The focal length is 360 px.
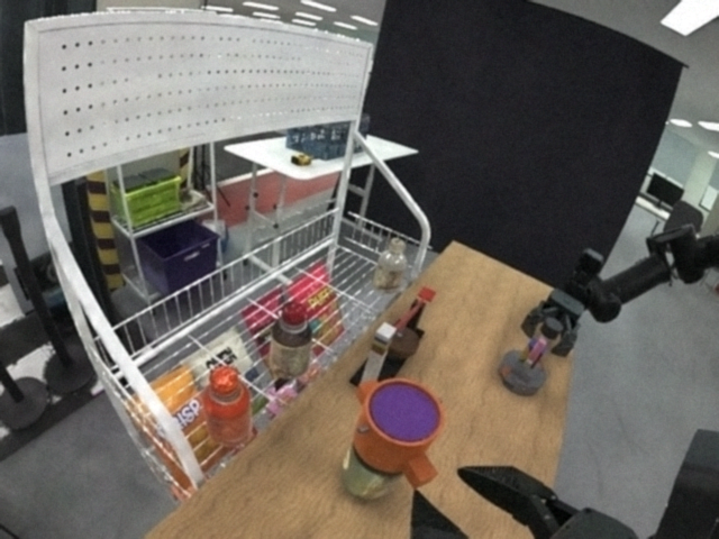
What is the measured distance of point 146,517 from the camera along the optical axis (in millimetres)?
895

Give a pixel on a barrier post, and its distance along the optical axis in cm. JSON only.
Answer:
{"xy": [61, 368], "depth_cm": 122.5}

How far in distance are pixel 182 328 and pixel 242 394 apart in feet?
4.914

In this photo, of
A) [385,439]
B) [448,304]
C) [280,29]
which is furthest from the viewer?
[448,304]

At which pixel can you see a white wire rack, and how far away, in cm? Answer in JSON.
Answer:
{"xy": [46, 173], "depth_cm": 28.1}

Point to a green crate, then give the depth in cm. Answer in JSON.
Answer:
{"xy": [160, 193], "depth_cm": 159.7}

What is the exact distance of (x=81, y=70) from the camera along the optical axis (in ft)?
0.866

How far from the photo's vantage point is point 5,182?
1067 mm

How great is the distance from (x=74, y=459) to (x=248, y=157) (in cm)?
164.2

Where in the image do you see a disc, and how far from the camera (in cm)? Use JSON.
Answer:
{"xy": [390, 413], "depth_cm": 29.7}

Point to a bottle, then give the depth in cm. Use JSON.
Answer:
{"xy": [296, 364], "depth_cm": 54.8}

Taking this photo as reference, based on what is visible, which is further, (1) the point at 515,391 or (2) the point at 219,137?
(1) the point at 515,391

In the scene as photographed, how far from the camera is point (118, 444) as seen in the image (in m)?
1.087

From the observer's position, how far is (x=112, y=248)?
1630 mm

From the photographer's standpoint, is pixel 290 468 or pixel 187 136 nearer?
pixel 290 468

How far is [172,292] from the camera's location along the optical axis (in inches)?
64.33

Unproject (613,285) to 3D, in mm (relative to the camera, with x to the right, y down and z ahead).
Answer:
(580, 37, 677)

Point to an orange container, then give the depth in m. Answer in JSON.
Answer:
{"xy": [396, 450], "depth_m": 0.276}

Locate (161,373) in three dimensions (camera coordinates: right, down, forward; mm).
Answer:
(-912, 478, 1433)

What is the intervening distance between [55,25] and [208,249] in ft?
5.294

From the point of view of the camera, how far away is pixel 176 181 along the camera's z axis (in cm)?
164.8

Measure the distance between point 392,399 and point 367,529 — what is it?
17.3 cm

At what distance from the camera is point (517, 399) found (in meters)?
0.527
